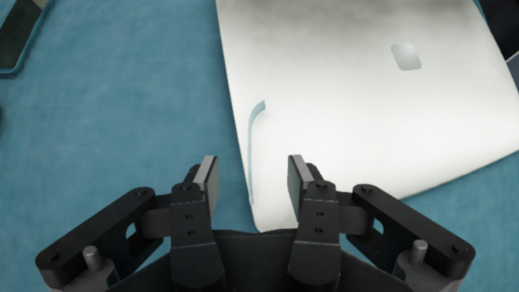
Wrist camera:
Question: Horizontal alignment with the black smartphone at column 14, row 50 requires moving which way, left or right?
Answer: left

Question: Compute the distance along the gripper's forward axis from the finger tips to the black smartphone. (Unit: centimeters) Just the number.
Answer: 9.5

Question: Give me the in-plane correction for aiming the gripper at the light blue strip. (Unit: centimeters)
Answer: right 0.4, then up 3.1

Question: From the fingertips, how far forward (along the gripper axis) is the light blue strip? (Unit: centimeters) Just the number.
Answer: 3.9

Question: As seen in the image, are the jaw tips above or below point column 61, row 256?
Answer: above

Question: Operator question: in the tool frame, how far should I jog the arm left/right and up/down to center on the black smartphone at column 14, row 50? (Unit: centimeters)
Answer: left 26.1, then up 9.1

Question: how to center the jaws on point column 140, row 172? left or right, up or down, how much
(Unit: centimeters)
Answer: left 8.3, then down 1.6

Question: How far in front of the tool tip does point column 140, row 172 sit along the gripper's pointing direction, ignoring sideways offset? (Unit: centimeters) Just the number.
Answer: 3.8

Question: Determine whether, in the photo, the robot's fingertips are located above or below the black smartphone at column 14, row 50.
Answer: below

